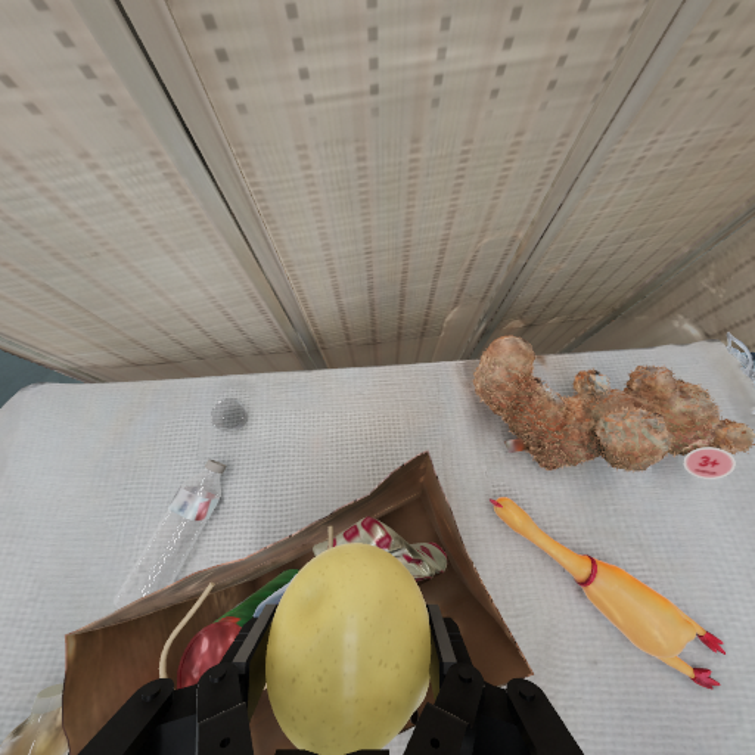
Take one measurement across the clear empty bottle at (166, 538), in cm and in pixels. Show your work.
Physical size ≈ 5.7 cm
Edges: (153, 531), (188, 552)
Size in pixels = √((188 - 153)² + (552 - 531)²) = 41 px
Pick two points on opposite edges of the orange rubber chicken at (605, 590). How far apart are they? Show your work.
Physical size ≈ 6.1 cm
Edges: (594, 605), (622, 569)
Size in pixels = √((622 - 594)² + (605 - 569)²) = 46 px
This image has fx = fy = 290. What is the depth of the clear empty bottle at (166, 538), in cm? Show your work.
Depth = focal length × physical size / size in pixels = 290 × 5.7 / 41 = 40.3 cm
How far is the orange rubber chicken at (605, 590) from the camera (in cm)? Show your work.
Depth = focal length × physical size / size in pixels = 290 × 6.1 / 46 = 38.5 cm
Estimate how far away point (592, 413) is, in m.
0.412
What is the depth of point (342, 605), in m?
0.116
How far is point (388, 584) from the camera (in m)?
0.124
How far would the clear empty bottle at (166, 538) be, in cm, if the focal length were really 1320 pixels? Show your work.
Depth = focal length × physical size / size in pixels = 1320 × 5.7 / 41 = 183.5 cm
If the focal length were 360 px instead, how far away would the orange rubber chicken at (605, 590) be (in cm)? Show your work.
Depth = focal length × physical size / size in pixels = 360 × 6.1 / 46 = 47.7 cm
